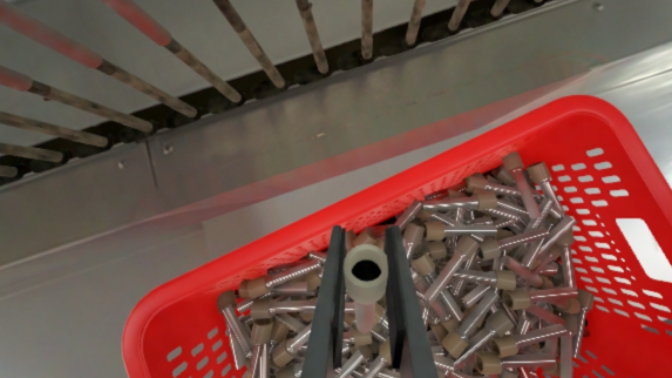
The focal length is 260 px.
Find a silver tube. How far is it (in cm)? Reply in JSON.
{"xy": [358, 269], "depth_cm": 13.0}
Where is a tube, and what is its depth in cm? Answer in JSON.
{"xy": [380, 359], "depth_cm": 30.2}
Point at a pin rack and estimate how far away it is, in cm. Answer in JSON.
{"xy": [520, 5], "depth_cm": 29.9}
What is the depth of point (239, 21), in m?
0.191
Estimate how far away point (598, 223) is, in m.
0.311
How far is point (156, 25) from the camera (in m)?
0.173
